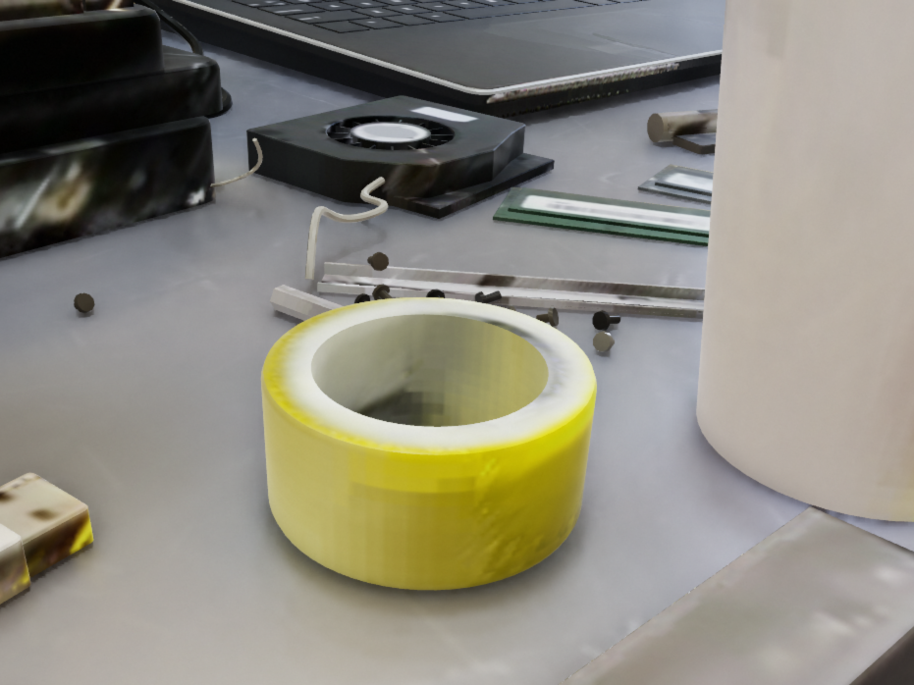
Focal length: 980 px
gripper aperture needed for the yellow white tape roll located at [433, 501] (cm)?
4.5 centimetres.

Tell me which of the yellow white tape roll located at [433, 501] and the green ram stick located at [629, 220] is more distant from the lens.
The green ram stick.

If I'm looking through this camera, how far away is the black cooling fan located at [450, 166] (cm)?
26.9 centimetres.

How much is the distance from the metal hinge located at [676, 128] to the green ram stick located at [629, 220] (cm)?
9.1 centimetres.

